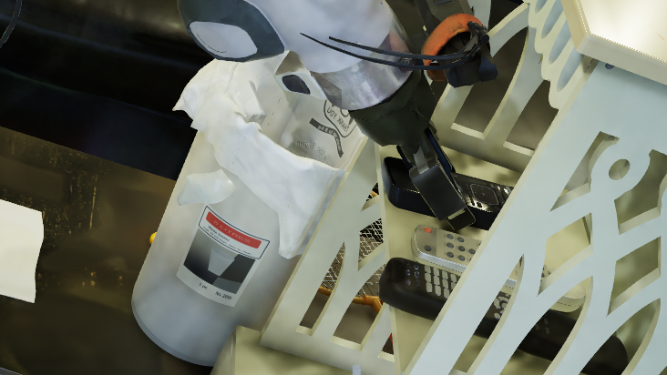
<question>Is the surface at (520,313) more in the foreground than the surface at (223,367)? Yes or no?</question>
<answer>yes</answer>
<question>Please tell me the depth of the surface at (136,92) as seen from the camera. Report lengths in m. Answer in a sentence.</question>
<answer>Measured from the camera, the surface at (136,92) is 2.40 metres away.</answer>
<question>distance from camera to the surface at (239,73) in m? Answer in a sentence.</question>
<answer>The distance from the camera to the surface at (239,73) is 1.72 metres.</answer>
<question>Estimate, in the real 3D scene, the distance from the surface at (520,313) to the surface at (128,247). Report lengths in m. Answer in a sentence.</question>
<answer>A string stretched from the surface at (520,313) to the surface at (128,247) would measure 0.80 metres.</answer>
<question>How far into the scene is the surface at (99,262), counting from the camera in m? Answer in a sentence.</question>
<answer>The z-distance from the camera to the surface at (99,262) is 1.89 metres.</answer>
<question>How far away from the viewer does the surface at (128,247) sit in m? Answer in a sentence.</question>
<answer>Measured from the camera, the surface at (128,247) is 1.94 metres away.</answer>
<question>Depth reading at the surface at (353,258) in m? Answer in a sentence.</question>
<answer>Looking through the camera, the surface at (353,258) is about 1.69 metres away.</answer>
